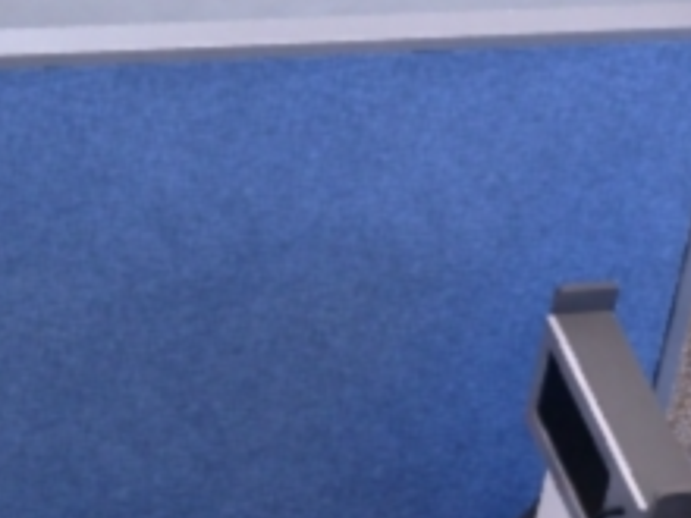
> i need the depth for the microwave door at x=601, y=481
3.94 meters.
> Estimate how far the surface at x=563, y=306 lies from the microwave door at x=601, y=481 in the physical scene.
0.23 meters.
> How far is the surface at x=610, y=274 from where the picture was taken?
4.18 meters.
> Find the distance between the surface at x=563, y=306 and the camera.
4.06 meters.
